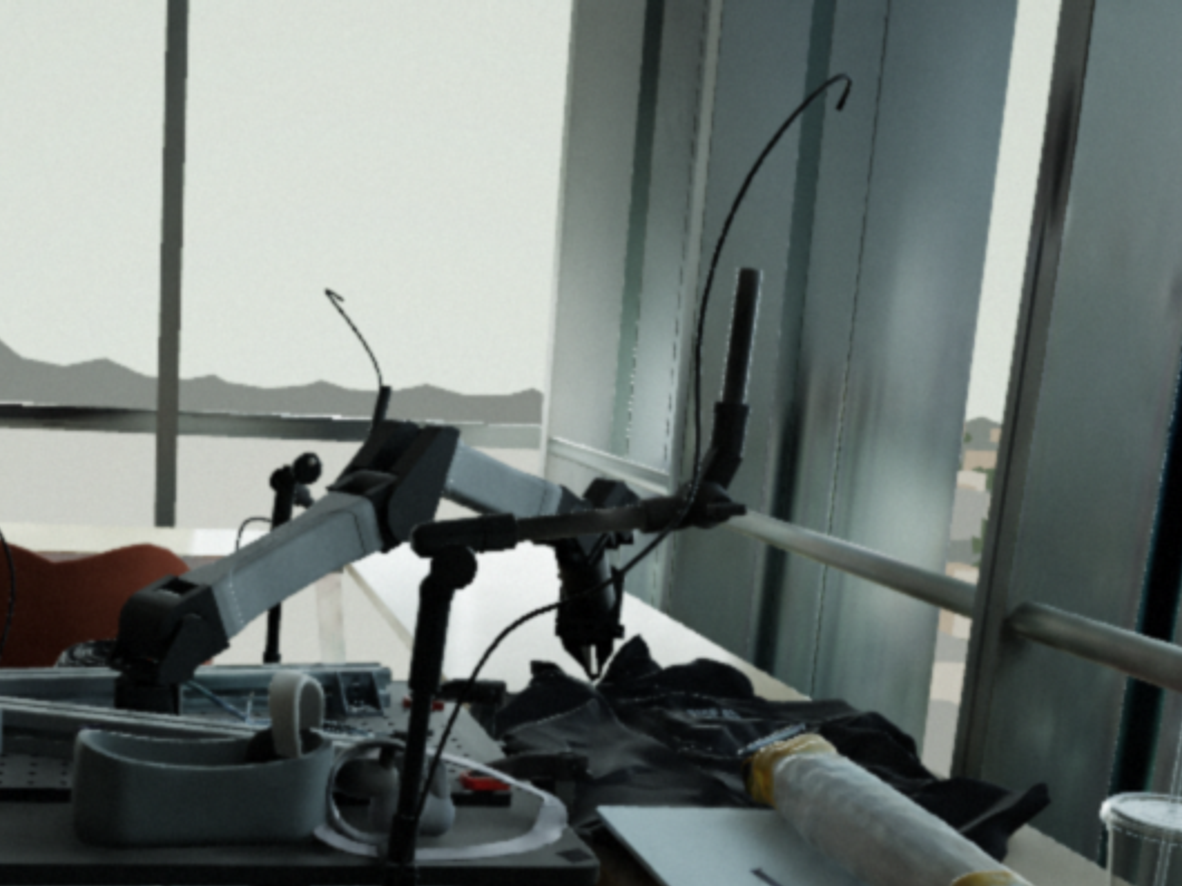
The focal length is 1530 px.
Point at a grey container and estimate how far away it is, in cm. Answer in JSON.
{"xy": [293, 771], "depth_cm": 112.2}
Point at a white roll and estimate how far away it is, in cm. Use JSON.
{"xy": [902, 838], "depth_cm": 113.1}
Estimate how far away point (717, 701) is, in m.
1.75
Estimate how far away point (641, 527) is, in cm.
110.9
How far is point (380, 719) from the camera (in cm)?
148.9
